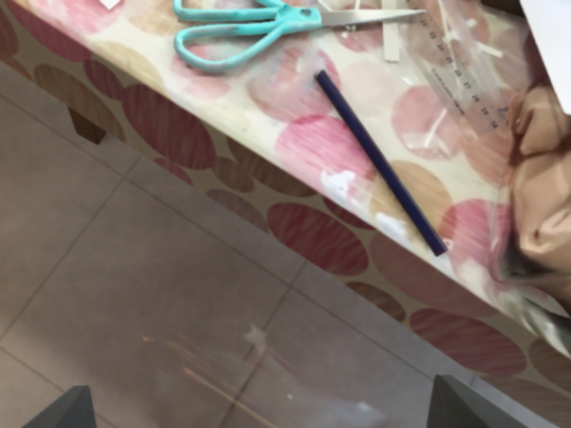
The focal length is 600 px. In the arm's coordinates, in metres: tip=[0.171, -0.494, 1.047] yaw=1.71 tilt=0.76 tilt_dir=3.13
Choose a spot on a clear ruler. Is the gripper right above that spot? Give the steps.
Clear ruler: at (471, 123)
Spot straight below the gripper: (176, 395)
Error right in the picture ≈ 0.172 m
Error up in the picture ≈ 0.168 m
Picture right, in the arm's axes = (cos(yaw), sin(yaw)) = (cos(1.71), sin(1.71)) = (-0.139, 0.990)
Picture up, in the arm's axes = (-sin(yaw), cos(yaw)) = (-0.990, -0.139)
Move = error right × picture right + error up × picture up = 0.172 × (-0.139, 0.990) + 0.168 × (-0.990, -0.139) = (-0.190, 0.147) m
Goal = tip + move = (0.171, -0.494) + (-0.190, 0.147) = (-0.019, -0.347) m
Distance to move = √((-0.190)² + 0.147²) = 0.240 m
Lined up (within 0.02 m)? 0.240 ≥ 0.02, so no
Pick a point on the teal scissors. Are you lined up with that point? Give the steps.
Teal scissors: at (283, 16)
Spot straight below the gripper: (176, 395)
Error right in the picture ≈ 0.051 m
Error up in the picture ≈ 0.232 m
Picture right, in the arm's axes = (cos(yaw), sin(yaw)) = (cos(1.71), sin(1.71)) = (-0.139, 0.990)
Picture up, in the arm's axes = (-sin(yaw), cos(yaw)) = (-0.990, -0.139)
Move = error right × picture right + error up × picture up = 0.051 × (-0.139, 0.990) + 0.232 × (-0.990, -0.139) = (-0.237, 0.018) m
Goal = tip + move = (0.171, -0.494) + (-0.237, 0.018) = (-0.066, -0.476) m
Distance to move = √((-0.237)² + 0.018²) = 0.238 m
Lined up (within 0.02 m)? 0.238 ≥ 0.02, so no
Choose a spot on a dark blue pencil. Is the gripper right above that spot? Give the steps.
Dark blue pencil: at (390, 173)
Spot straight below the gripper: (176, 395)
Error right in the picture ≈ 0.114 m
Error up in the picture ≈ 0.129 m
Picture right, in the arm's axes = (cos(yaw), sin(yaw)) = (cos(1.71), sin(1.71)) = (-0.139, 0.990)
Picture up, in the arm's axes = (-sin(yaw), cos(yaw)) = (-0.990, -0.139)
Move = error right × picture right + error up × picture up = 0.114 × (-0.139, 0.990) + 0.129 × (-0.990, -0.139) = (-0.144, 0.095) m
Goal = tip + move = (0.171, -0.494) + (-0.144, 0.095) = (0.027, -0.399) m
Distance to move = √((-0.144)² + 0.095²) = 0.173 m
Lined up (within 0.02 m)? 0.173 ≥ 0.02, so no
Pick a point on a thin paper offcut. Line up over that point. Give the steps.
Thin paper offcut: at (392, 39)
Spot straight below the gripper: (176, 395)
Error right in the picture ≈ 0.125 m
Error up in the picture ≈ 0.226 m
Picture right, in the arm's axes = (cos(yaw), sin(yaw)) = (cos(1.71), sin(1.71)) = (-0.139, 0.990)
Picture up, in the arm's axes = (-sin(yaw), cos(yaw)) = (-0.990, -0.139)
Move = error right × picture right + error up × picture up = 0.125 × (-0.139, 0.990) + 0.226 × (-0.990, -0.139) = (-0.241, 0.092) m
Goal = tip + move = (0.171, -0.494) + (-0.241, 0.092) = (-0.070, -0.402) m
Distance to move = √((-0.241)² + 0.092²) = 0.258 m
Lined up before the move (within 0.02 m)? 0.258 ≥ 0.02, so no
